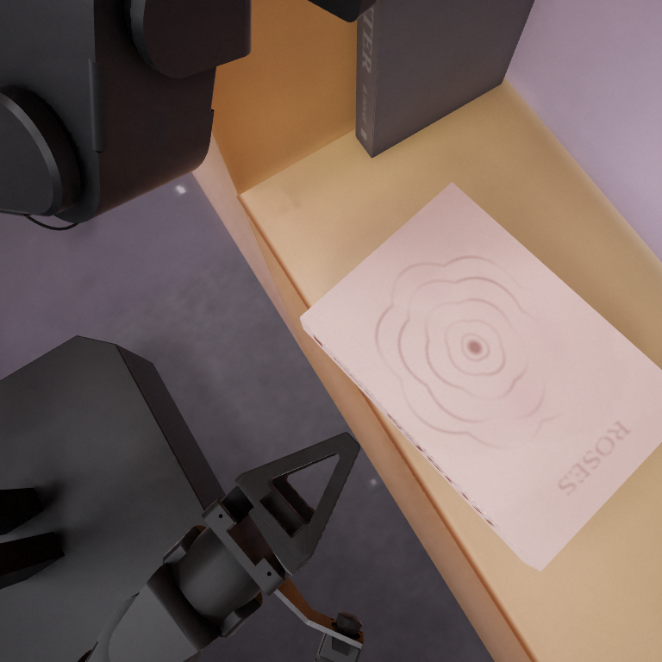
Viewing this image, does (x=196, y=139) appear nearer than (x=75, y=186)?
No

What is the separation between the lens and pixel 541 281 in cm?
38.8

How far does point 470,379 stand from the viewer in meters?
0.373

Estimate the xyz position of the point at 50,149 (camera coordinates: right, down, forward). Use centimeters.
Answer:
(-8.9, -5.8, 16.8)

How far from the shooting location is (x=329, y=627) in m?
0.345

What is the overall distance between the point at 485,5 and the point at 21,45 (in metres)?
0.380

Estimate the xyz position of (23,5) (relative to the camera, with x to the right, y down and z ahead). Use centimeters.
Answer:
(-8.9, -9.5, 15.3)

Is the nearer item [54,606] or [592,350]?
[592,350]

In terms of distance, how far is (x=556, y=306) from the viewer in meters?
0.383

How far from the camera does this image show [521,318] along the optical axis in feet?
1.253

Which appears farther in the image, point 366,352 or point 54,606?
point 54,606

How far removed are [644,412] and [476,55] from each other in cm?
33.7

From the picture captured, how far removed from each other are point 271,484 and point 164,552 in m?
0.759

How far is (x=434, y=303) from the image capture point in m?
0.387

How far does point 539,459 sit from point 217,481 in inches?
38.26

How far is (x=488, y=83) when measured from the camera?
0.535m

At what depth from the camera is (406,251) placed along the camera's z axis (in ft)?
1.306
